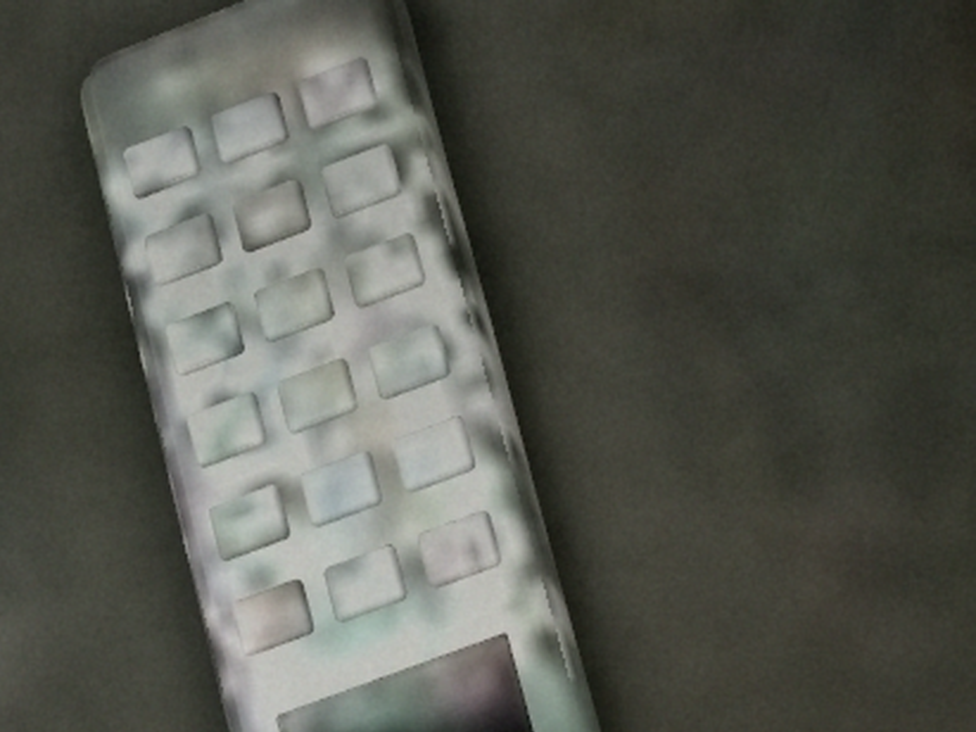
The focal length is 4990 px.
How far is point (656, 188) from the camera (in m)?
0.657
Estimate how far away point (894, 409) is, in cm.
63.3
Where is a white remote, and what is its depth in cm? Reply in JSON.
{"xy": [409, 616], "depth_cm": 63.5}
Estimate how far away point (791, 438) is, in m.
0.636
